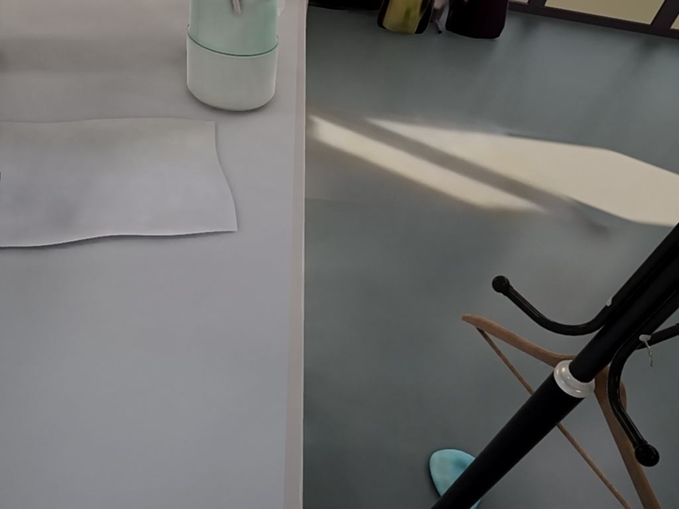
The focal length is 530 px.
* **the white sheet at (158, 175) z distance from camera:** 0.495 m
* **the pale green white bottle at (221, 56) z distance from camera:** 0.547 m
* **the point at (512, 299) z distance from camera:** 0.645 m
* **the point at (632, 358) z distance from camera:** 2.037 m
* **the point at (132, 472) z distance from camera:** 0.315 m
